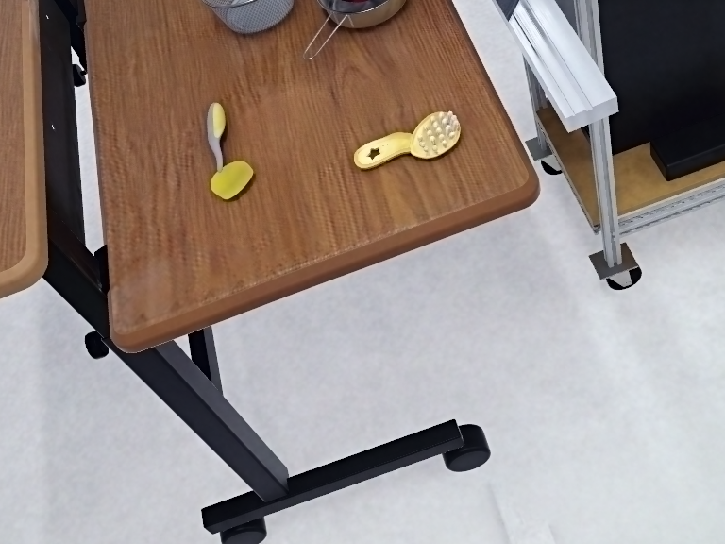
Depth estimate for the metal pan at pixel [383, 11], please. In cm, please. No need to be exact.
98 cm
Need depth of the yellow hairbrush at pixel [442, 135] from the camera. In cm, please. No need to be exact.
86 cm
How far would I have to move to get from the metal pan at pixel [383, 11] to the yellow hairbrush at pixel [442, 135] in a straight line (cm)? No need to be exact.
20 cm
